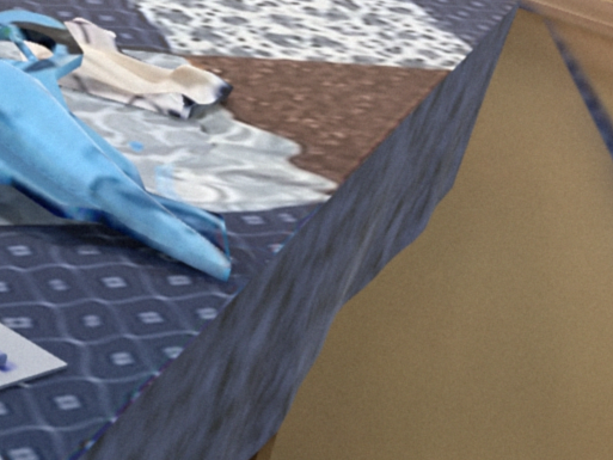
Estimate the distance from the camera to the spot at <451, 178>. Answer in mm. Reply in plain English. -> Estimated at 1131 mm.
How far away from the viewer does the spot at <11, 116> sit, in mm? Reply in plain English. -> Roughly 576 mm from the viewpoint.
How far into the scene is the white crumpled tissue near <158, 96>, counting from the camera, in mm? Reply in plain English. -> That's 717 mm.
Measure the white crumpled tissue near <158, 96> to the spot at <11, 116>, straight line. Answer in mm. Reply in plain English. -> Straight line: 150 mm.
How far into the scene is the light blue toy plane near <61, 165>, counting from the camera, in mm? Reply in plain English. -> Approximately 573 mm.
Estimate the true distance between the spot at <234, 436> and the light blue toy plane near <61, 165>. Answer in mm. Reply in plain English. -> The distance is about 189 mm.
